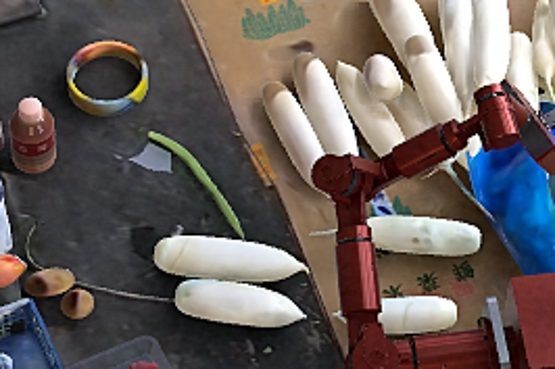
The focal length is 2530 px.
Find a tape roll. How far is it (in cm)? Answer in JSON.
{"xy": [130, 57], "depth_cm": 465.8}
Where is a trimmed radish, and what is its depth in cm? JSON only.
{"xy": [380, 130], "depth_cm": 454.7}
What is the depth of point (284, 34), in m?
4.734
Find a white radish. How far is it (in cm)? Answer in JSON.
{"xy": [276, 307], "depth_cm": 431.9}
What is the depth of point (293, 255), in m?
4.451
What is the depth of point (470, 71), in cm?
456.1
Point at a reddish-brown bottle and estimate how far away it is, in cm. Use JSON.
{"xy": [28, 146], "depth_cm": 444.3}
